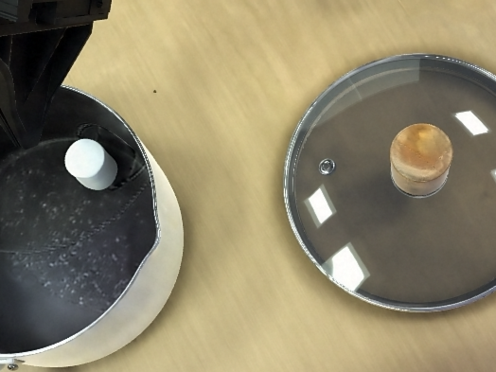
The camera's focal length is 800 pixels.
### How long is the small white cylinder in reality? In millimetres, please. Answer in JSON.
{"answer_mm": 36}

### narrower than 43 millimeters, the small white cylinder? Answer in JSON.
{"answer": true}

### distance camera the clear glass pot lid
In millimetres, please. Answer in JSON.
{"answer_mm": 460}

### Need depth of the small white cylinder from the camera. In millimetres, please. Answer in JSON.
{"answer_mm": 510}

